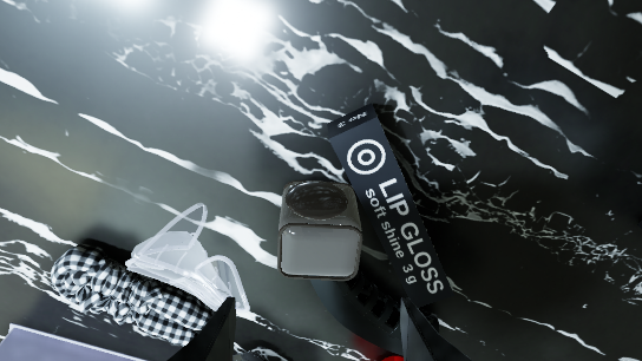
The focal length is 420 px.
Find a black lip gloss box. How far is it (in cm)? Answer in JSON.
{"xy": [374, 151], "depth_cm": 19.7}
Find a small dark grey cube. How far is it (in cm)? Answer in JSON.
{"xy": [318, 217], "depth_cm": 19.3}
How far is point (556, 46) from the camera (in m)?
0.194
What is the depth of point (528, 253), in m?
0.252
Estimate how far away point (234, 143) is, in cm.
21.7
